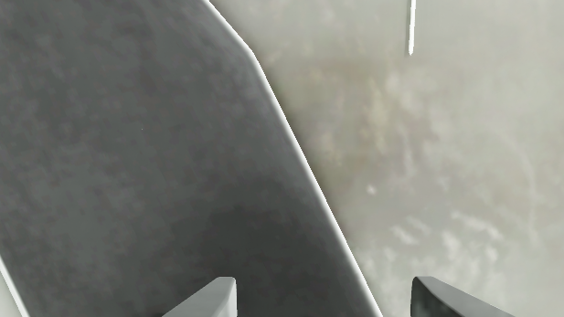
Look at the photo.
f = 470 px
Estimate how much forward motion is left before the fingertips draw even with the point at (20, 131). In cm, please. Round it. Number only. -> 2
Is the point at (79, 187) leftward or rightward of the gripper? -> left
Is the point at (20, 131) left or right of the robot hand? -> left
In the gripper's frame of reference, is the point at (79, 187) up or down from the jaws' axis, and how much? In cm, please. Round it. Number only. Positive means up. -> 2
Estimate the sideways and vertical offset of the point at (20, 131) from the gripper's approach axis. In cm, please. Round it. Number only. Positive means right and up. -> [-8, 4]
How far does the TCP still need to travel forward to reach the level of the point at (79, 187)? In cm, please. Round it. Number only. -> 2
